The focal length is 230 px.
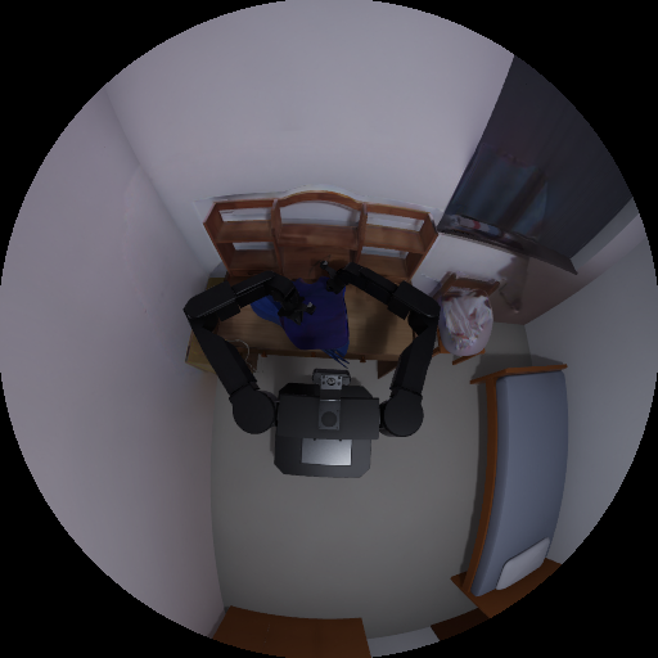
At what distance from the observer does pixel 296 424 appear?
538 mm

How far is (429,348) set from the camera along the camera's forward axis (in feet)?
2.16

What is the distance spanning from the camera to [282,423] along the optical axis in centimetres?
53.8

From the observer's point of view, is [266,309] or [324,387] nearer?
[324,387]

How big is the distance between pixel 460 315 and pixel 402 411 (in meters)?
0.97

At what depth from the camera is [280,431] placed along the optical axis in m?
0.53

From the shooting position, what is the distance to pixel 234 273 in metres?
1.10

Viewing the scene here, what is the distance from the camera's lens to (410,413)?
0.56 metres

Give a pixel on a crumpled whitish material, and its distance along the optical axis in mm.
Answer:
(467, 330), 1248 mm

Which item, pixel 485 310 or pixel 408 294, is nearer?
pixel 408 294

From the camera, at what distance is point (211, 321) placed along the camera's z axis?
0.67 m

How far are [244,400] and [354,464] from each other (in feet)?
3.39

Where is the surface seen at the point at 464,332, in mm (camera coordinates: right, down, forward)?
(846, 20, 1255)

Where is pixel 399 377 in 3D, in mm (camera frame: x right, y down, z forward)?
(203, 140, 632)

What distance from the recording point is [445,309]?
1.31 meters

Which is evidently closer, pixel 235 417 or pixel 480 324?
pixel 235 417

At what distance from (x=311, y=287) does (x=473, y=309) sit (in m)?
0.99

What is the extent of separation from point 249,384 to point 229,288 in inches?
12.20
